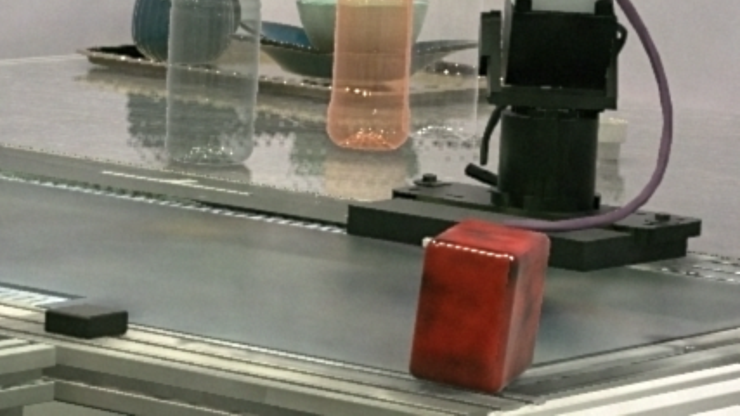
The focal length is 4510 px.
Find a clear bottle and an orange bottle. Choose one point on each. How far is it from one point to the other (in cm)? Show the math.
Clear bottle: at (200, 136), depth ≈ 316.1 cm
Orange bottle: at (368, 13), depth ≈ 328.8 cm
Difference across the image ≈ 15.0 cm
Depth difference = 328.8 − 316.1 = 12.7 cm
Distance = √(difference across the image² + depth difference²) = √(15.0² + 12.7²) = 19.7 cm
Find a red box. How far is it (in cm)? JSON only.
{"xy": [482, 297], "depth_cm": 231.1}
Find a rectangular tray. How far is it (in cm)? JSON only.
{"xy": [111, 54], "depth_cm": 374.0}
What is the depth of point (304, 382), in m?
2.332
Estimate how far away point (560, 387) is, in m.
2.358
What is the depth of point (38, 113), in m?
3.425
